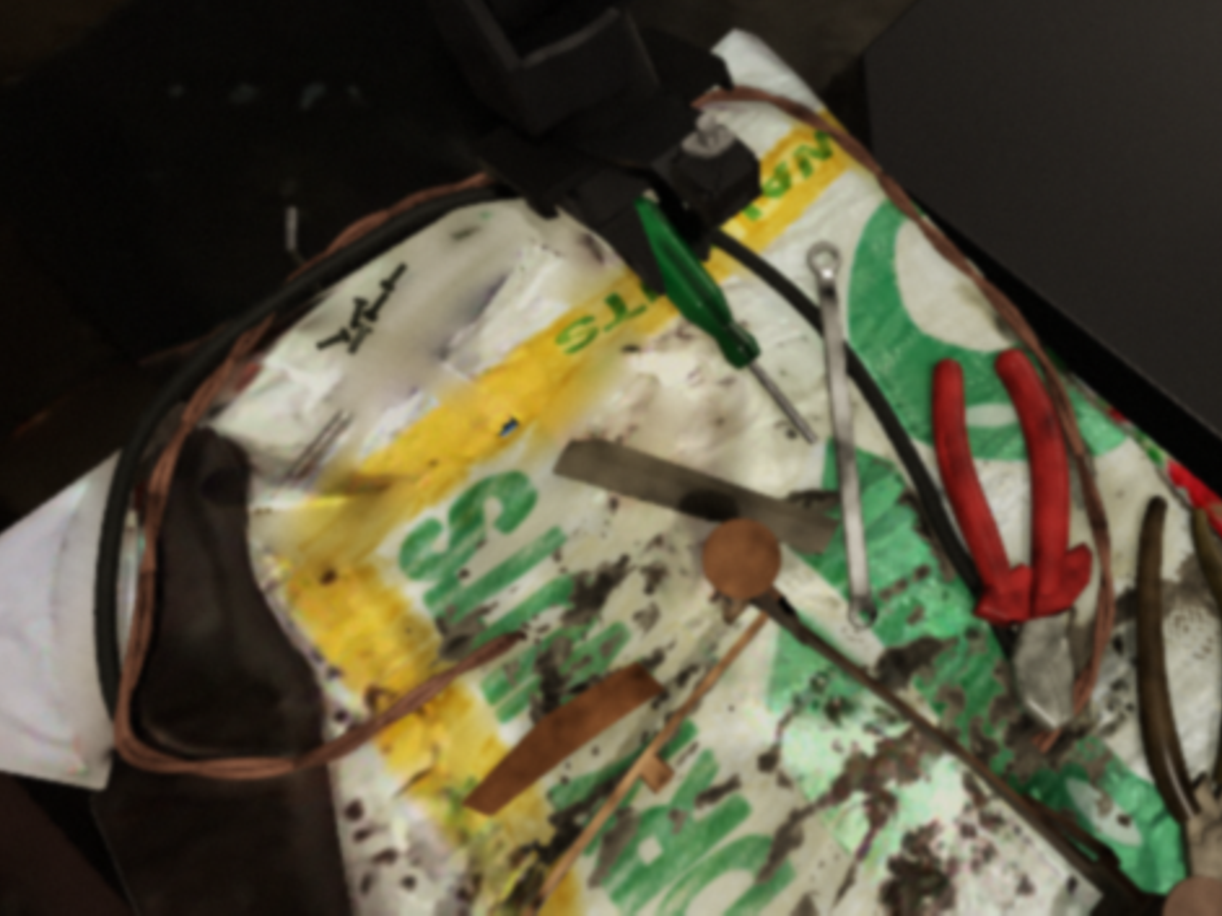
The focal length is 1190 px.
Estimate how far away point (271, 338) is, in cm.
61.1
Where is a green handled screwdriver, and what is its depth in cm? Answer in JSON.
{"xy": [712, 307], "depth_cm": 56.5}
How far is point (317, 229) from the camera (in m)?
1.019
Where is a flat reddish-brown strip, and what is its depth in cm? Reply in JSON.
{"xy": [517, 769], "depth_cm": 52.5}
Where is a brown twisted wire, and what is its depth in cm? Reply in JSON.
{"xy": [434, 686], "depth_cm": 54.2}
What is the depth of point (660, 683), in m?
0.548
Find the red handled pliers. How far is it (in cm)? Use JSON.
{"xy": [1039, 642], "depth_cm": 54.4}
